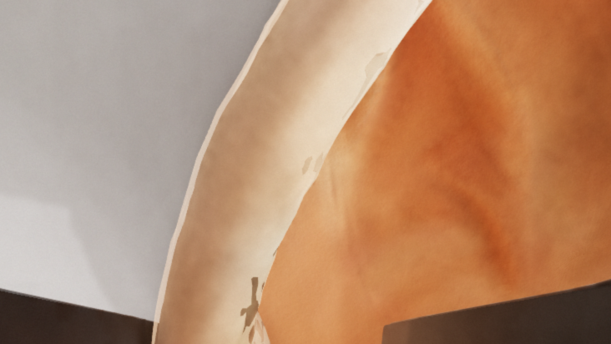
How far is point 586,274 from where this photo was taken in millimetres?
154

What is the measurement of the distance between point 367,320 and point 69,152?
103mm

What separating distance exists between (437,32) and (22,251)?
0.136 m

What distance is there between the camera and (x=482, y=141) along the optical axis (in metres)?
0.135

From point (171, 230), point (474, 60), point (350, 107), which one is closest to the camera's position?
point (350, 107)

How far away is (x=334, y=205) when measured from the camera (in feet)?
0.444

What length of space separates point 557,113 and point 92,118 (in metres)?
0.126

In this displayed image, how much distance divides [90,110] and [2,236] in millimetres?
50

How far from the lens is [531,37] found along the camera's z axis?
117mm

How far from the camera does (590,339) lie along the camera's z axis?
0.128 feet

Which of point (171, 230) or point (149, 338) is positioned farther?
point (171, 230)

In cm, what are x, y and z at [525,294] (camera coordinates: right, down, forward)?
(6.6, 3.7, 15.2)

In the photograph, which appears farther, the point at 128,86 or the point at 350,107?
the point at 128,86

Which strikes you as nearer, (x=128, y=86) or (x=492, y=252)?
(x=128, y=86)

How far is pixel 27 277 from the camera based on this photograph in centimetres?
14.3

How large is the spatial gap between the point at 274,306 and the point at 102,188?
2.43 inches

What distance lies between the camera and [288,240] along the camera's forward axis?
0.136 metres

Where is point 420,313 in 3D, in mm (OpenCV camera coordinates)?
(35, 44, 153)

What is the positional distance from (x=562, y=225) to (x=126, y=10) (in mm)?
137

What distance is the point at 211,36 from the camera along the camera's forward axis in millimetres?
124

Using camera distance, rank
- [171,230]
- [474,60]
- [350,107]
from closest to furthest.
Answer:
[350,107]
[474,60]
[171,230]

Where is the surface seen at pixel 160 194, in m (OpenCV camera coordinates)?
(-0.043, 0.007, 0.138)

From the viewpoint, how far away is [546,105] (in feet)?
0.414
